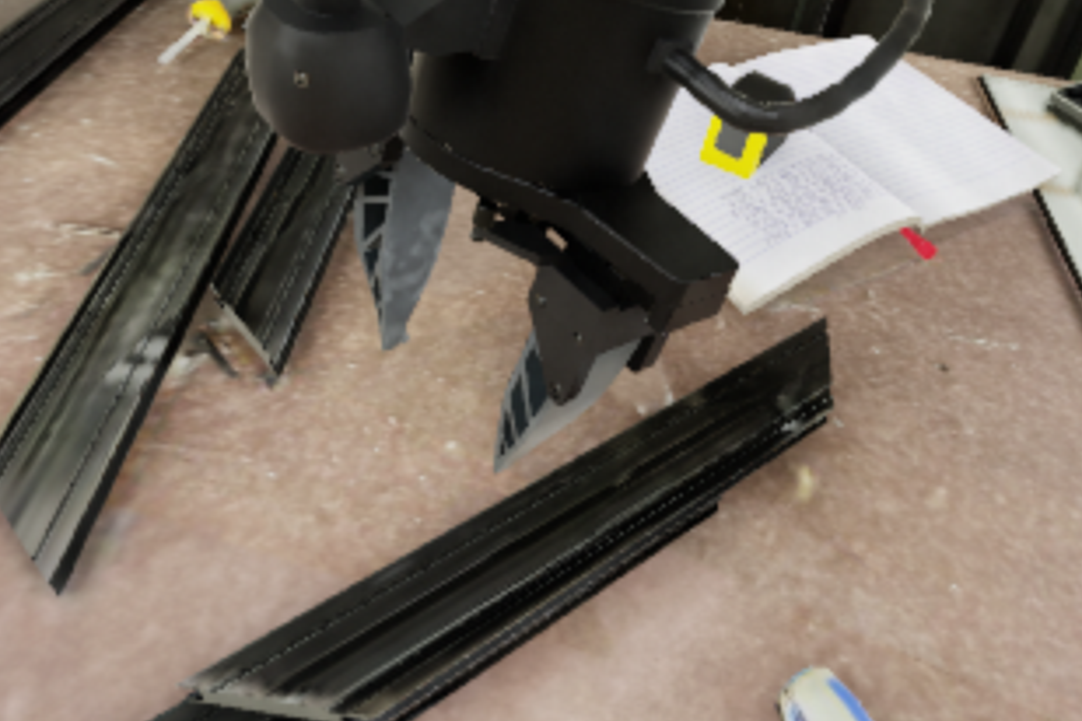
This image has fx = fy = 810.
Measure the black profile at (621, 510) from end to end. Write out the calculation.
True size ≈ 25.6 cm
Opposite edges: (266, 712), (829, 392)
Size in the image = √((829 − 266)² + (712 − 392)²) = 648 px
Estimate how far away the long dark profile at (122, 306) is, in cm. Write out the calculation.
True size ≈ 4.8 cm
Opposite edges: (87, 290), (185, 336)
Size in the image = √((185 − 87)² + (336 − 290)²) = 108 px
Depth = focal length × true size / size in the image = 810 × 4.8 / 108 = 36.0 cm
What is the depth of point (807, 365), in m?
0.400
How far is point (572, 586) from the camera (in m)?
0.310
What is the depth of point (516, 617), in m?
0.287
